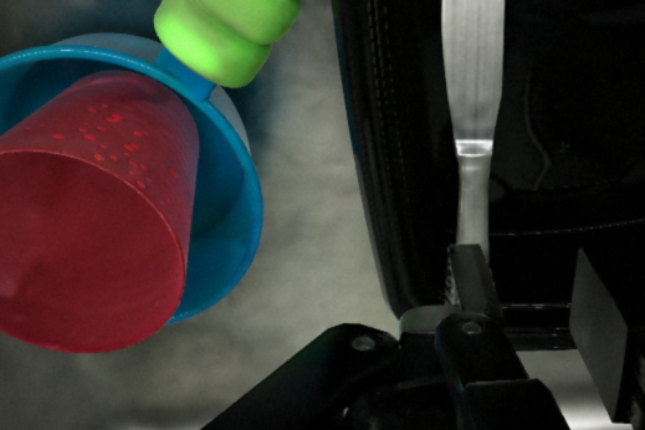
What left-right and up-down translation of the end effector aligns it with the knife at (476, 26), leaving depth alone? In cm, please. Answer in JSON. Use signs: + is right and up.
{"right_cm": -0.3, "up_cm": 4.9}
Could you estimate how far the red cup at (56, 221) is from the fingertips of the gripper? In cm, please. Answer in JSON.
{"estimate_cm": 18.3}
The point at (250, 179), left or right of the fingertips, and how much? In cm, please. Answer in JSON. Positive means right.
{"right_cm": -7.8}
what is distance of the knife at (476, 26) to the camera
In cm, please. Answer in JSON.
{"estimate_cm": 23.7}
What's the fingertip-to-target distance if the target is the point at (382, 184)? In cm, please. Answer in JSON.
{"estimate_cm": 8.8}
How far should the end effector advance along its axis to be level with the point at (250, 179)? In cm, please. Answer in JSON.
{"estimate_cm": 8.3}
